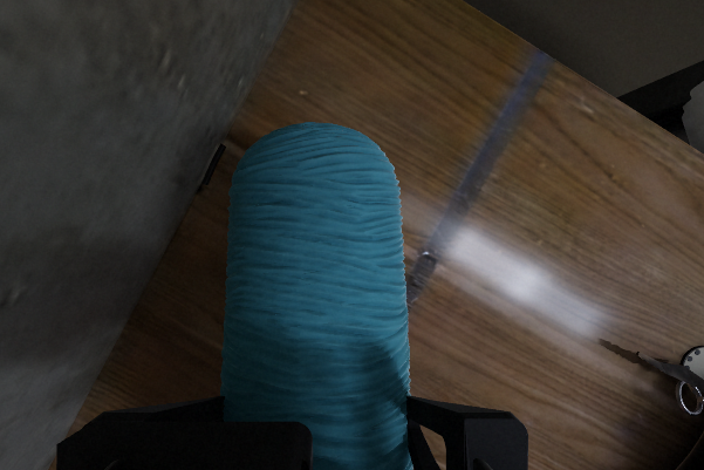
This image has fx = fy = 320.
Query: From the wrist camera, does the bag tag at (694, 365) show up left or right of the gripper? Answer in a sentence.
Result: Relative to my fingers, the bag tag is on my right.
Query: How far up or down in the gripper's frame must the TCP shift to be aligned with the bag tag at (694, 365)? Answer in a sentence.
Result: The up/down offset of the bag tag at (694, 365) from the tool axis, in the gripper's frame, is 32 millimetres down.
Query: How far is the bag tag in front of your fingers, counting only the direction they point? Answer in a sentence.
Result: Depth-wise, along the approach, the bag tag lies in front of the fingers by 143 millimetres.
